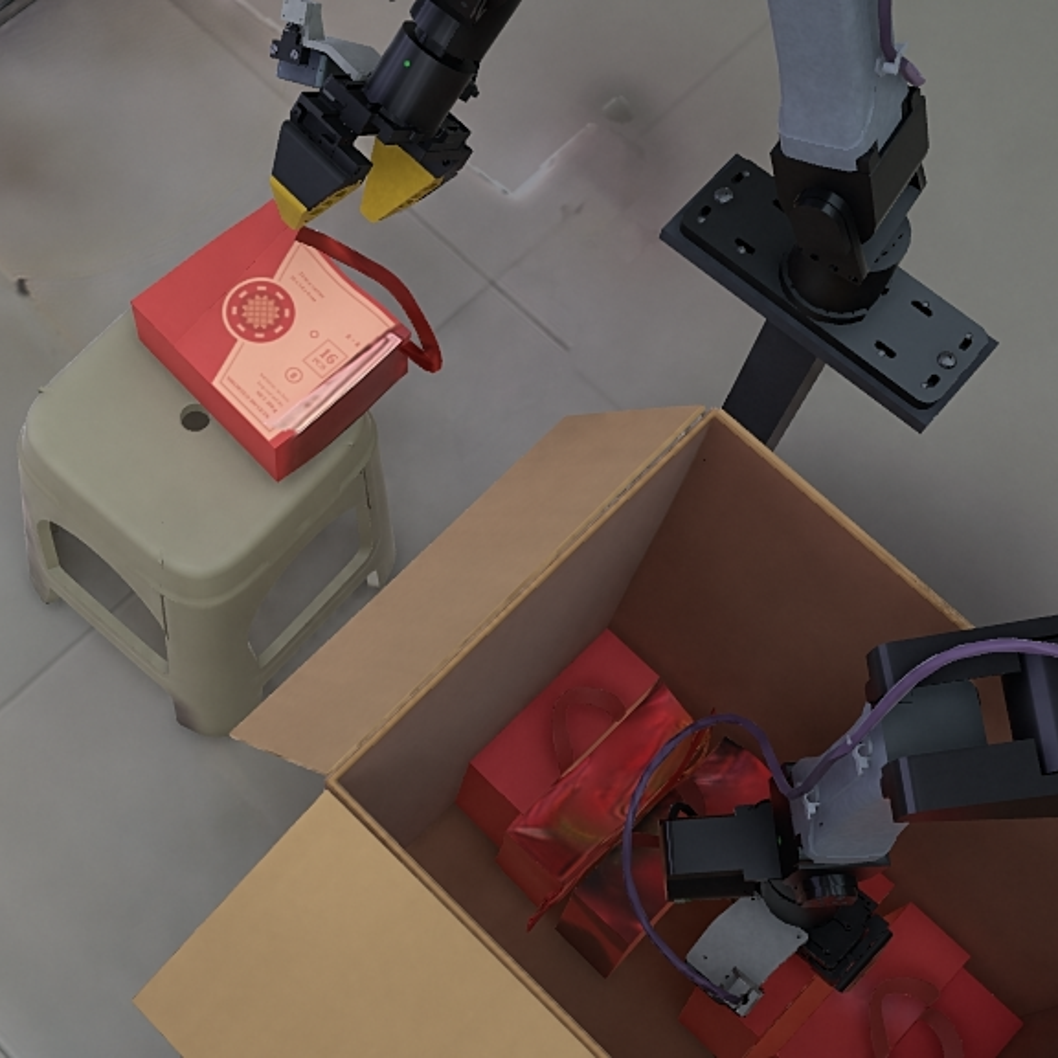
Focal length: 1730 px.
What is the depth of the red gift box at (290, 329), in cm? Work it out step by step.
True size ≈ 17.0 cm
Endpoints: (194, 398), (381, 264)
Size in the image = √((381 - 194)² + (398 - 264)²) = 230 px
Depth = focal length × true size / size in the image = 1730 × 17.0 / 230 = 127.9 cm
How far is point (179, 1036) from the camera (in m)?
0.962
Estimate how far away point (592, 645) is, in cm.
139.0
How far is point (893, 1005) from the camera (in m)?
1.286
